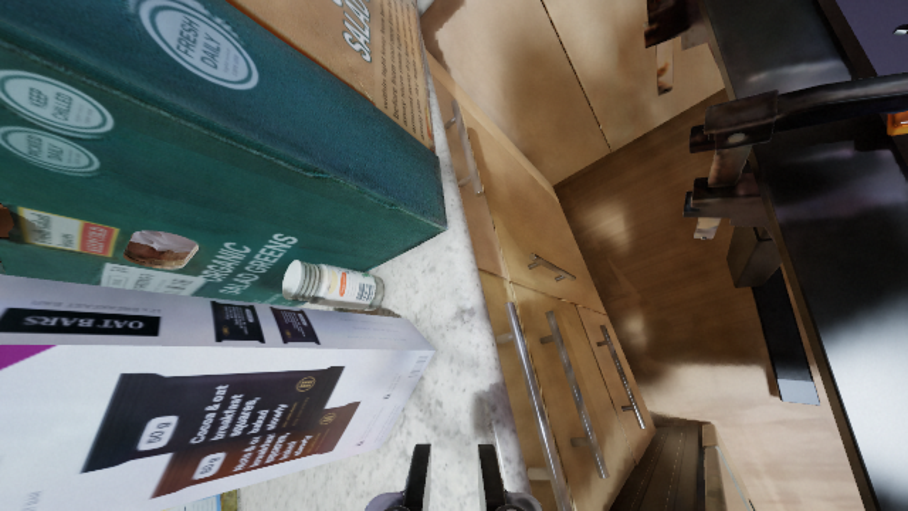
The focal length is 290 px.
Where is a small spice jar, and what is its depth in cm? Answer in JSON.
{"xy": [318, 287], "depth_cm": 29.4}
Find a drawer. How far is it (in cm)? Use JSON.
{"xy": [573, 409], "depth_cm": 40.8}
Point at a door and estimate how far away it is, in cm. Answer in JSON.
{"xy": [519, 205], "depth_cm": 63.5}
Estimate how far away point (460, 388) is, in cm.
25.3
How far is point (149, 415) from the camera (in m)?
0.145
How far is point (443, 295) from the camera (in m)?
0.292
